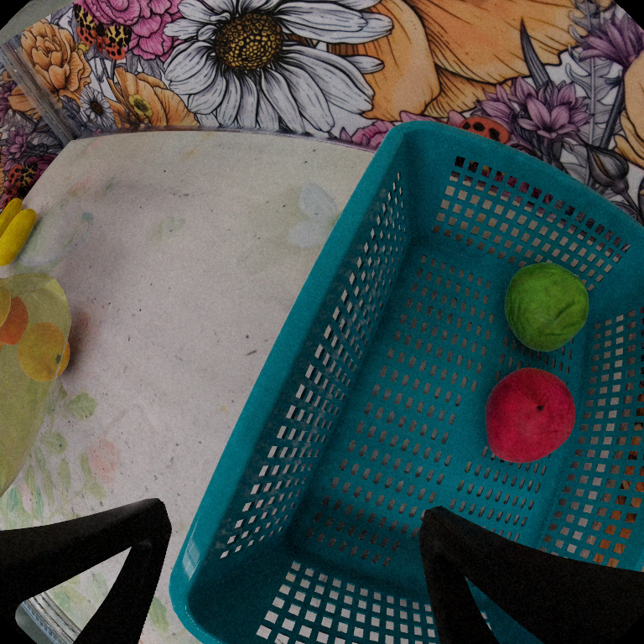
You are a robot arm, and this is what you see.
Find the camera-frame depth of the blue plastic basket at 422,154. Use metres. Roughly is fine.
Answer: 0.18 m
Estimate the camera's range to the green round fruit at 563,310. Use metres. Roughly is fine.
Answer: 0.16 m
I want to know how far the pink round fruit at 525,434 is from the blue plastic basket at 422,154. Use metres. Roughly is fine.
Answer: 0.20 m
